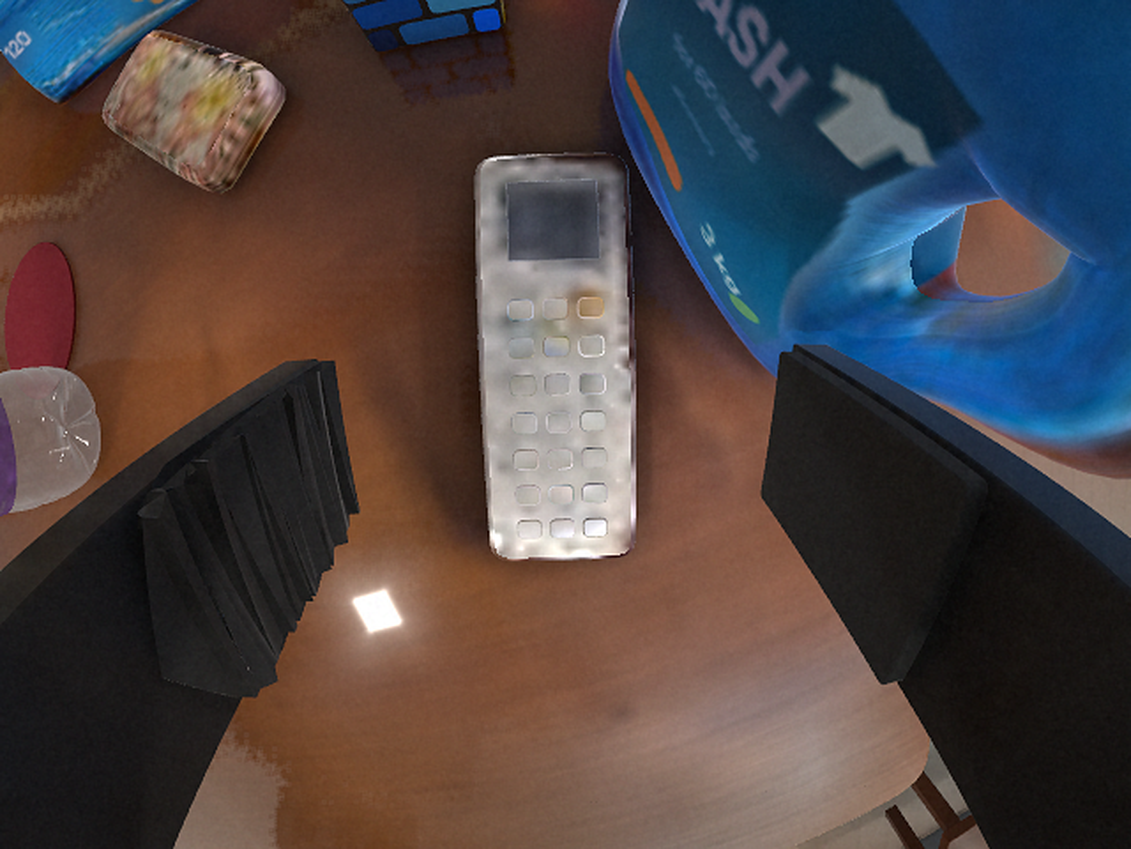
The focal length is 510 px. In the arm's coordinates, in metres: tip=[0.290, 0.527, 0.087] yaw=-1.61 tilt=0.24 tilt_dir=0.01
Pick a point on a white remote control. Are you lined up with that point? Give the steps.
White remote control: at (527, 372)
Where the gripper would land: (559, 389)
Offset right in the picture ≈ -0.009 m
Offset up in the picture ≈ 0.006 m
Picture right, in the arm's axes = (cos(yaw), sin(yaw)) = (cos(-1.61), sin(-1.61)) = (-0.039, -0.999)
Picture up, in the arm's axes = (-sin(yaw), cos(yaw)) = (0.999, -0.039)
Move = offset right × picture right + offset up × picture up = -0.009 × (-0.039, -0.999) + 0.006 × (0.999, -0.039) = (0.006, 0.009) m
Goal = tip + move = (0.290, 0.527) + (0.006, 0.009) = (0.296, 0.536) m
Length of the move = √(0.006² + 0.009²) = 0.011 m
Lined up (within 0.02 m)? 0.011 < 0.02, so yes
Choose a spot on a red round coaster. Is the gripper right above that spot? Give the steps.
Red round coaster: at (50, 315)
Where the gripper would land: (559, 389)
Offset right in the picture ≈ -0.267 m
Offset up in the picture ≈ 0.054 m
Picture right, in the arm's axes = (cos(yaw), sin(yaw)) = (cos(-1.61), sin(-1.61)) = (-0.039, -0.999)
Picture up, in the arm's axes = (-sin(yaw), cos(yaw)) = (0.999, -0.039)
Move = offset right × picture right + offset up × picture up = -0.267 × (-0.039, -0.999) + 0.054 × (0.999, -0.039) = (0.064, 0.265) m
Goal = tip + move = (0.290, 0.527) + (0.064, 0.265) = (0.354, 0.792) m
Length of the move = √(0.064² + 0.265²) = 0.273 m
Lined up (within 0.02 m)? 0.273 ≥ 0.02, so no
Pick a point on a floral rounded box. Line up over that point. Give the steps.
Floral rounded box: at (216, 107)
Where the gripper would land: (559, 389)
Offset right in the picture ≈ -0.131 m
Offset up in the picture ≈ 0.119 m
Picture right, in the arm's axes = (cos(yaw), sin(yaw)) = (cos(-1.61), sin(-1.61)) = (-0.039, -0.999)
Picture up, in the arm's axes = (-sin(yaw), cos(yaw)) = (0.999, -0.039)
Move = offset right × picture right + offset up × picture up = -0.131 × (-0.039, -0.999) + 0.119 × (0.999, -0.039) = (0.124, 0.126) m
Goal = tip + move = (0.290, 0.527) + (0.124, 0.126) = (0.414, 0.653) m
Length of the move = √(0.124² + 0.126²) = 0.177 m
Lined up already (within 0.02 m)? 0.177 ≥ 0.02, so no
